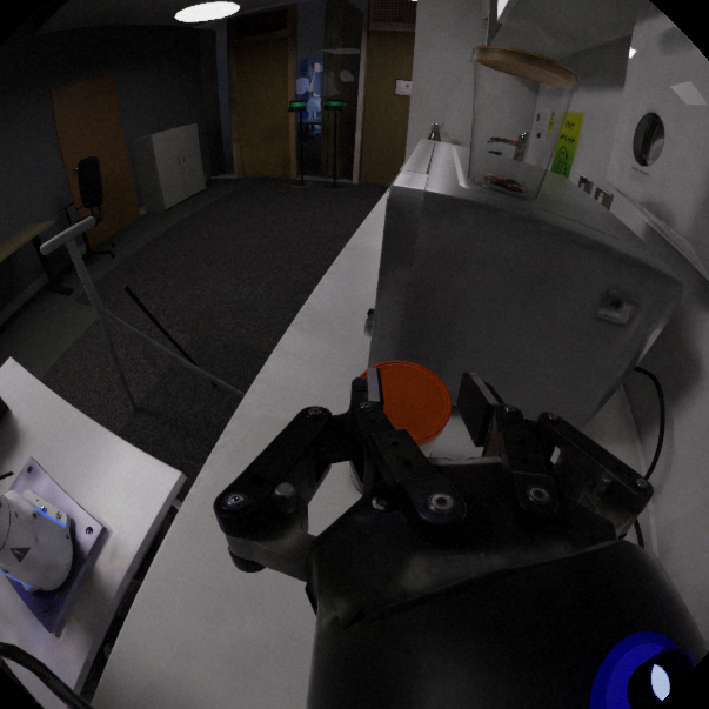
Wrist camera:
est. distance the surface at (x=400, y=343) to the surface at (x=467, y=325): 7.1 cm.
3D dist the surface at (x=675, y=326) to the surface at (x=279, y=606): 60.1 cm.
lens-to-surface at (x=675, y=326) distance: 29.8 cm.
the surface at (x=509, y=373) depth estimate: 30.8 cm.
